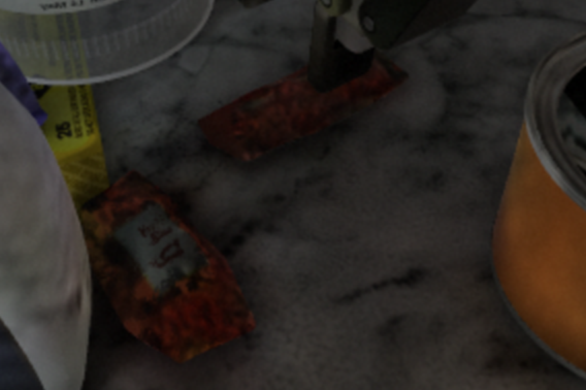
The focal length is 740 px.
The physical width of the red wrapped sweet at (168,287) comes out to 3.5 cm.
